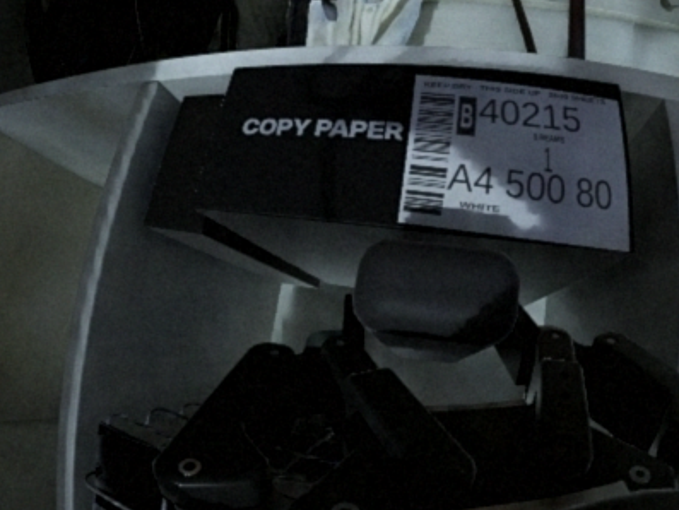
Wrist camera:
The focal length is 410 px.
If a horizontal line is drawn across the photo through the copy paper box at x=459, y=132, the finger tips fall below it.
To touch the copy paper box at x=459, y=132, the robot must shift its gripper 0.8 inches to the right, 2.8 inches up and 1.7 inches forward.
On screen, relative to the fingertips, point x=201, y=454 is lower.
